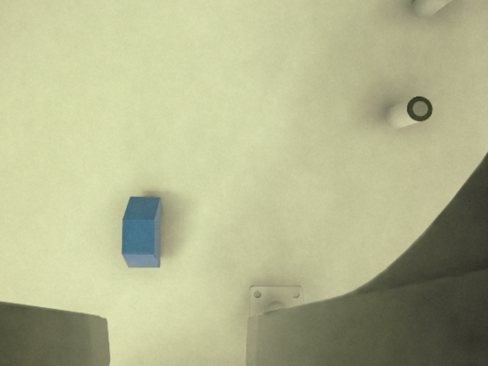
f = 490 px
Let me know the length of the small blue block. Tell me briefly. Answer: I make the small blue block about 0.021 m.
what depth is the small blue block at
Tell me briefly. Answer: The small blue block sits about 0.138 m away.
